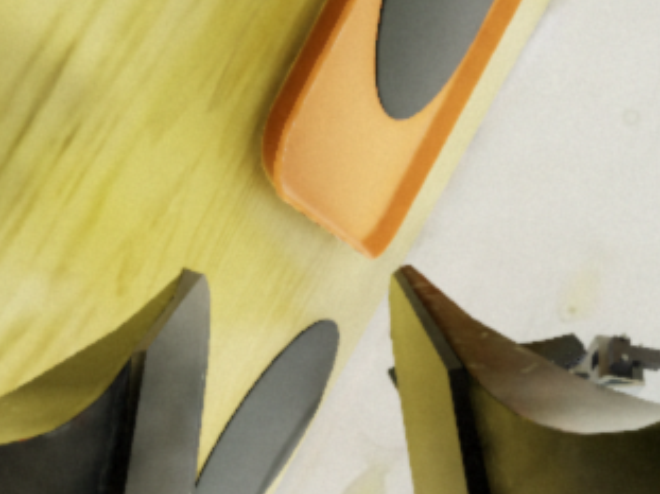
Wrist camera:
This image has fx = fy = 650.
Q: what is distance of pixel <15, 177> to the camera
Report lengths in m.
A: approx. 0.154 m
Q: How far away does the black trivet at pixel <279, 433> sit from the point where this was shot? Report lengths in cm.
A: approx. 46.4 cm
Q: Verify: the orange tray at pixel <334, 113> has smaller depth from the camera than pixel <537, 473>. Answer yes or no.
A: no
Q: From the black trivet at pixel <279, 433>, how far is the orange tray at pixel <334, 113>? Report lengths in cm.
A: approx. 26.2 cm
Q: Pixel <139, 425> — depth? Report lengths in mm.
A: approx. 88 mm
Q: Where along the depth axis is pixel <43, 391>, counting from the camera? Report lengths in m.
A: approx. 0.083 m
